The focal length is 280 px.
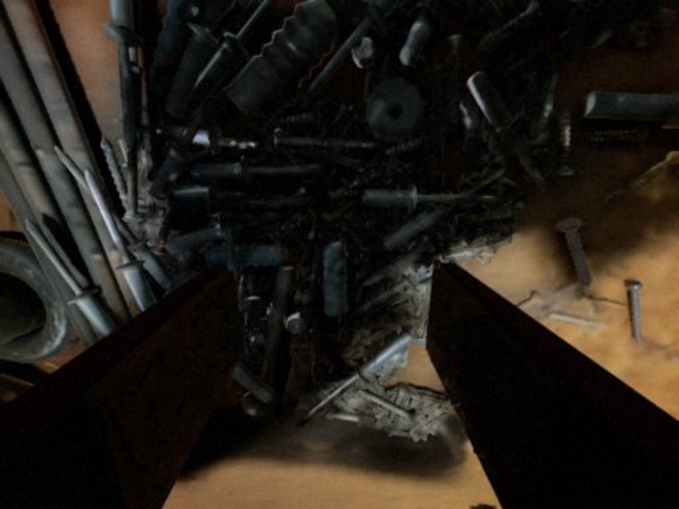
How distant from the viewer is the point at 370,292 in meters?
0.106

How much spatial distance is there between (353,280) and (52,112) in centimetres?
10.5

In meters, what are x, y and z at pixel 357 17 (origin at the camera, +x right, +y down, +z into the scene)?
(0.005, -0.068, 0.081)

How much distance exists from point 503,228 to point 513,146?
0.027m

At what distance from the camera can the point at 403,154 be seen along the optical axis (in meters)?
0.094

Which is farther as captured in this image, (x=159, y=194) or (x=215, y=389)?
(x=159, y=194)

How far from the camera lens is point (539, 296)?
0.106 metres

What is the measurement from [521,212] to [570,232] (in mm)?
25

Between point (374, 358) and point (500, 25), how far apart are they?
11.3cm

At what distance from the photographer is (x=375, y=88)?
0.083 m

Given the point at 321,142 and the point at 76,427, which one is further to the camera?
the point at 321,142

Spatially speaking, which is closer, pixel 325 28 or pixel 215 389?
pixel 215 389

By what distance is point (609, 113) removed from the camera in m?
0.086

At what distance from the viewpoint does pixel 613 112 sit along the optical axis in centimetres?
8.6

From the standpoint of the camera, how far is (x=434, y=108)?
8.3cm

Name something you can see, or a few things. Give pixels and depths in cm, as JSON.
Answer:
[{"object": "screw", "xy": [564, 170], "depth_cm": 9.3}]

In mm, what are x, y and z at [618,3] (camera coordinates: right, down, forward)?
(77, -69, 78)

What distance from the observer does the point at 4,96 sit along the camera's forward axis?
83 mm
